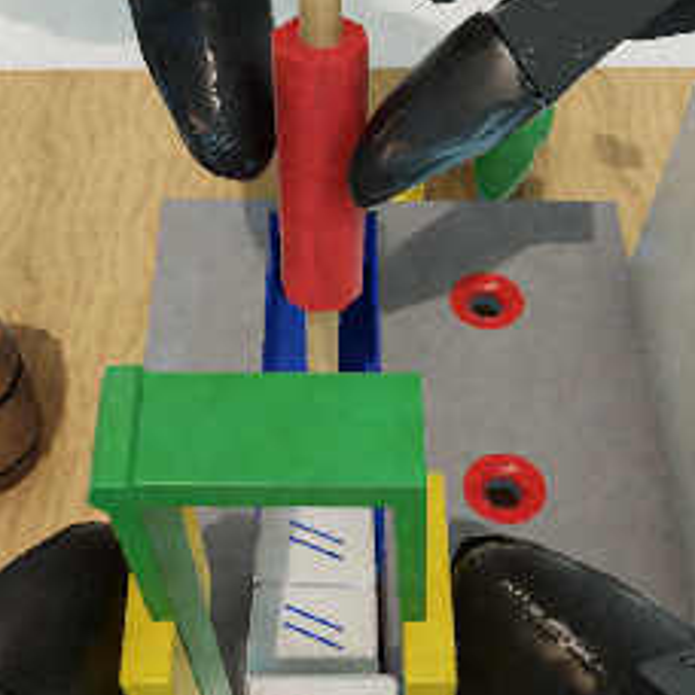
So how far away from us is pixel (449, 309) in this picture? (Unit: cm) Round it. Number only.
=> 27
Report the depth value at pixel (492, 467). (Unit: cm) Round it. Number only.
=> 24
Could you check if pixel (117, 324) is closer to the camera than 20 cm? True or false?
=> False
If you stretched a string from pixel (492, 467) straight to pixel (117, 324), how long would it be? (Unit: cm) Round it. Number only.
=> 16
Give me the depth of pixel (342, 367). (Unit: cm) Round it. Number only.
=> 29
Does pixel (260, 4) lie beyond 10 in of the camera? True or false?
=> False
